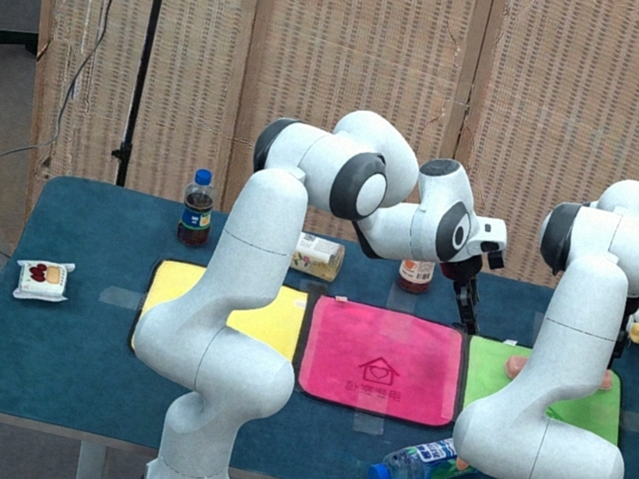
Input: which is deeper the dark brown bottle at pixel column 412, row 276 or the surface at column 280, row 160
Output: the dark brown bottle at pixel column 412, row 276
Input: So how far is the pink cloth at pixel column 402, row 356 from the dark drink bottle at pixel column 195, row 217?
Output: ~0.48 m
Input: How far is the white snack packet at pixel column 54, row 277 from me, looking through this camera?
Output: ~3.48 m
Input: What is the depth value of the pink cloth at pixel column 402, row 356?
Output: ~3.53 m
Input: The surface at column 323, row 213 is how far from the camera?
Output: ~4.41 m
Input: Let me know the depth of the surface at column 572, row 412.
Output: ~3.49 m
Input: checking depth order, the surface at column 557, row 192 or the surface at column 359, row 365 nearer the camera?
Output: the surface at column 359, row 365
